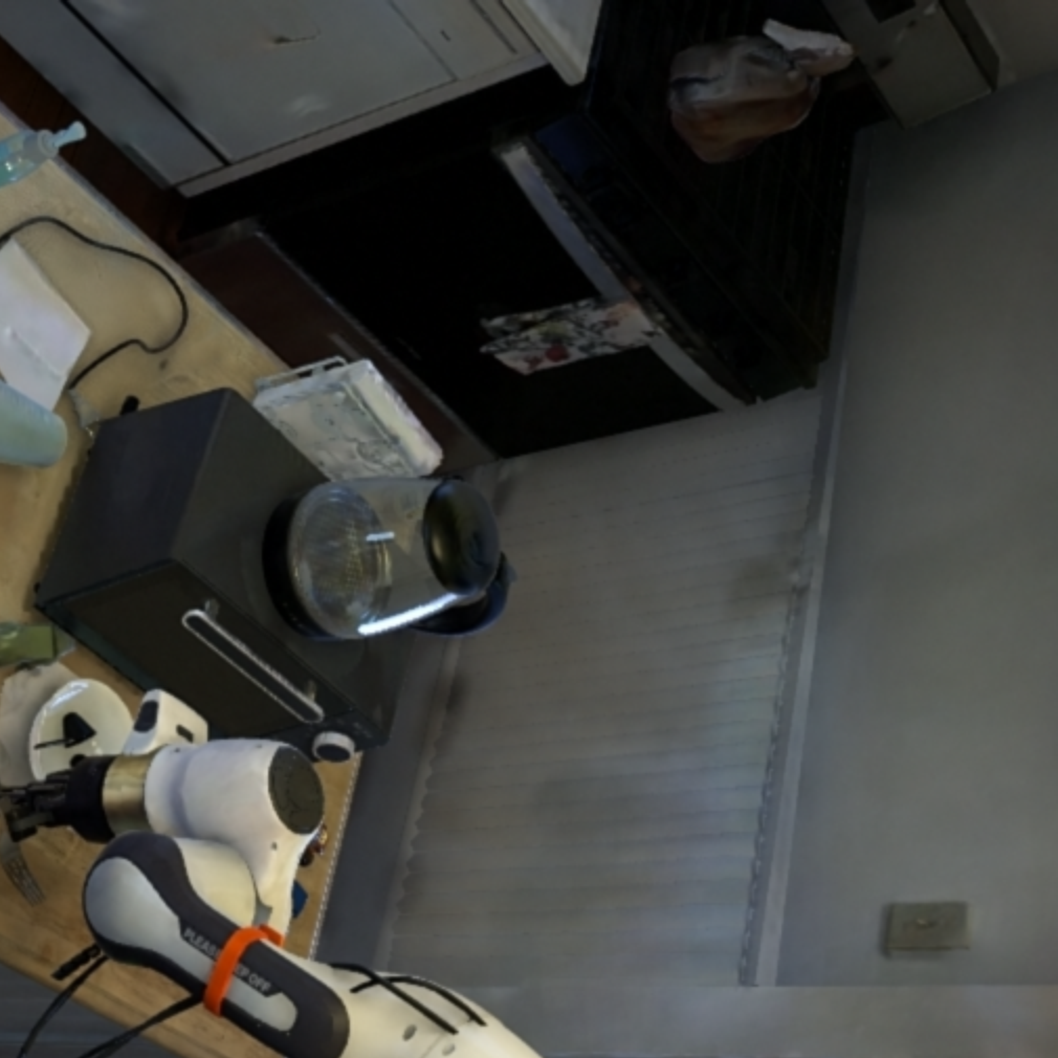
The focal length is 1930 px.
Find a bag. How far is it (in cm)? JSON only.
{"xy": [725, 74], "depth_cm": 293.6}
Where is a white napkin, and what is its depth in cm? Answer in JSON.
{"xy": [7, 311], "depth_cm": 194.1}
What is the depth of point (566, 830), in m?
3.311
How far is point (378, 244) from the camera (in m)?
3.286
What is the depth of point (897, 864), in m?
2.893
